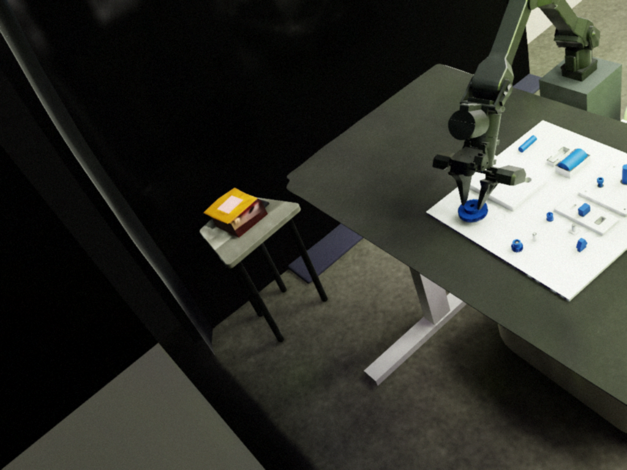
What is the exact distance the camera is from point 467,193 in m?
1.379

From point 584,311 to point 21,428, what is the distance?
2.089 metres

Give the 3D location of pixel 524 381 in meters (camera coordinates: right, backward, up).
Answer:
(0.667, -2.042, -0.463)

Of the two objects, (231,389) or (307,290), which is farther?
(307,290)

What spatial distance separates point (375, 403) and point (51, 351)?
1182 mm

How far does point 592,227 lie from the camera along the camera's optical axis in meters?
1.268

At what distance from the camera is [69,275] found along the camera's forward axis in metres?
2.264

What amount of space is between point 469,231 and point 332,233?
1.400 m

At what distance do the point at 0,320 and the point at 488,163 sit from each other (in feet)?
5.641

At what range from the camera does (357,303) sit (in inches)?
97.17

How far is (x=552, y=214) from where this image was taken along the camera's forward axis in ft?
4.308

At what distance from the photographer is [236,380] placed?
238.6cm

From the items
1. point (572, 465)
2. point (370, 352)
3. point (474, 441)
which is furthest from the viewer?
point (370, 352)

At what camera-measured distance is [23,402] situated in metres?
2.366

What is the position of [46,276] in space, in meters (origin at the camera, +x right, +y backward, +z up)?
(-0.915, -2.212, -0.144)

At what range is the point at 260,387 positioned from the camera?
7.645ft

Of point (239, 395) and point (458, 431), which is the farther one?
point (239, 395)
